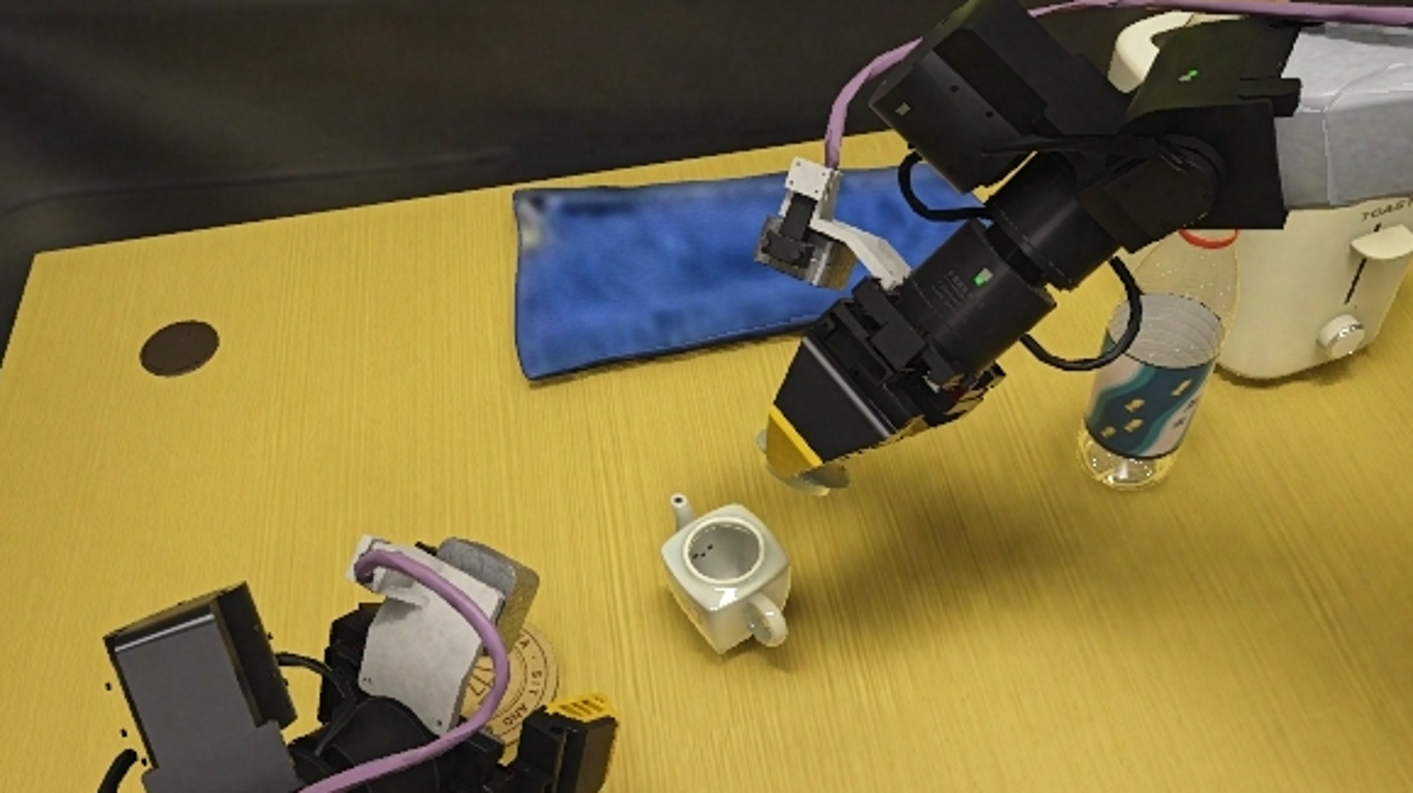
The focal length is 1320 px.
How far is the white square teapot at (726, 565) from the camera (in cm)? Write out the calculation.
True size ≈ 8.6 cm
Edge pixels: (726, 505), (726, 650)
Size in the image = 650 − 505 = 145 px
Distance from the camera = focal length × true size ÷ size in the image = 1320 × 8.6 ÷ 145 = 78.3 cm
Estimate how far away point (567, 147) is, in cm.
116.7
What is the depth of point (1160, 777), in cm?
72.1
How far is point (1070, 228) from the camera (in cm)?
57.1
